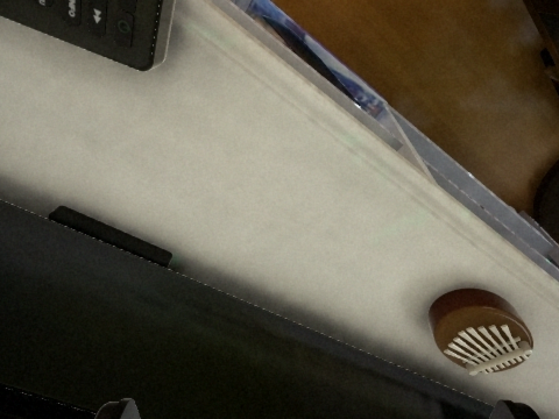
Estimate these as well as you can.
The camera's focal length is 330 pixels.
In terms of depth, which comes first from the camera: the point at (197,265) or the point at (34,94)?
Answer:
The point at (34,94) sits closer.
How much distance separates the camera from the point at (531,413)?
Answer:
Somewhere near 7.1 cm.
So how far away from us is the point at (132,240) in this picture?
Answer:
Around 18.4 cm.
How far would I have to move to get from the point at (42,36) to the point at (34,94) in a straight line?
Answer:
Approximately 2.7 cm.
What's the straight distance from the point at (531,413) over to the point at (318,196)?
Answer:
roughly 11.3 cm
